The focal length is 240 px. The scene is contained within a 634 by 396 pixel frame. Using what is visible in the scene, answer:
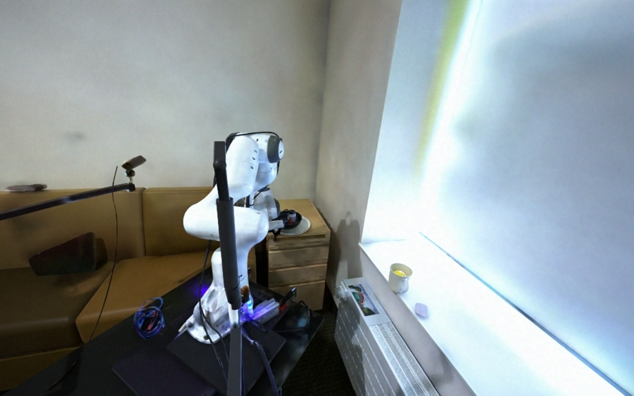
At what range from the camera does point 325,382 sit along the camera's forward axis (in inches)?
54.80

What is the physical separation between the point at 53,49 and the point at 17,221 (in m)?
1.026

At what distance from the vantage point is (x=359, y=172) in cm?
136.9

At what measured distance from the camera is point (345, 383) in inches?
54.96

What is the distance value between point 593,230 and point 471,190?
0.423m

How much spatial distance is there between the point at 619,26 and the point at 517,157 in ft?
1.345

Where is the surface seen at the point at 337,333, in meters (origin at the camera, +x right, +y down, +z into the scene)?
(0.118, 0.794, 1.434)

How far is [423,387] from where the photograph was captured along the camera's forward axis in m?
0.847

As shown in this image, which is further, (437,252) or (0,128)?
(0,128)

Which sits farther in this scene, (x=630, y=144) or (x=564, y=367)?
(x=564, y=367)

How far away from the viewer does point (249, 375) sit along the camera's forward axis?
2.169ft

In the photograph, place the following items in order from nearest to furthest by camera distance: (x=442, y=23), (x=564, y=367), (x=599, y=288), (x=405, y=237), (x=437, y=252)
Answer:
(x=599, y=288) < (x=564, y=367) < (x=442, y=23) < (x=437, y=252) < (x=405, y=237)

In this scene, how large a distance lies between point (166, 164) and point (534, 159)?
2118 mm

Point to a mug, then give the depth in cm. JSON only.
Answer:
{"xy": [395, 284], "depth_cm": 100.6}

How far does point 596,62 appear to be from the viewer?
0.709 m

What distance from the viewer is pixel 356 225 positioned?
1419 mm

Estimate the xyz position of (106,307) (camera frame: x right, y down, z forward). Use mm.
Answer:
(-1063, 551, 1231)

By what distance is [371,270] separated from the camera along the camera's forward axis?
1273 millimetres
